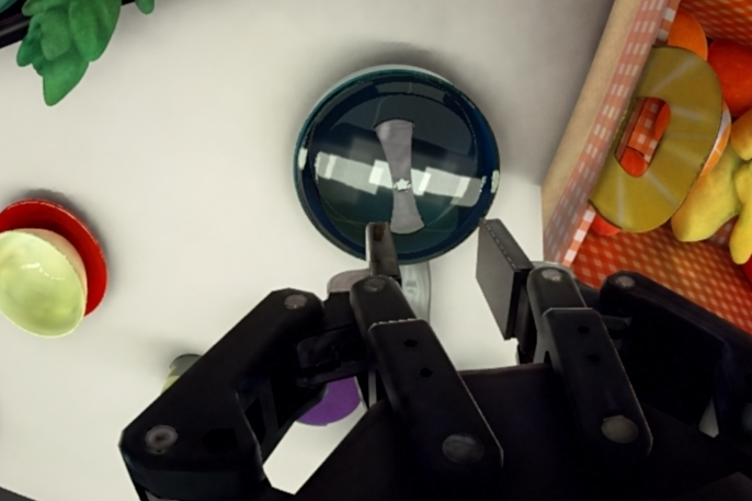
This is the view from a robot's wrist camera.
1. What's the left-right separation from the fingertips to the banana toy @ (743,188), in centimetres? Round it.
20 cm to the right
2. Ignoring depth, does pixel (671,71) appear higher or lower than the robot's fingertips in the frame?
Higher
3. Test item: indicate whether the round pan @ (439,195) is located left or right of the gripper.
Right
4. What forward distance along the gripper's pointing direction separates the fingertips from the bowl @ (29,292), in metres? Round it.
Roughly 0.15 m
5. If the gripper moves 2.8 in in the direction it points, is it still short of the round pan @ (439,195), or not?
Yes
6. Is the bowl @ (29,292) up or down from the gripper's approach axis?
Down
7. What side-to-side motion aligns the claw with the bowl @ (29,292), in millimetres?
252 mm to the left
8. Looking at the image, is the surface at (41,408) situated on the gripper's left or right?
Left
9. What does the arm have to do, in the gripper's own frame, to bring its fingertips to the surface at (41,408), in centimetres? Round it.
30 cm to the left, then 24 cm down, then 17 cm forward
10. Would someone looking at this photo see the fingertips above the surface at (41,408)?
Yes
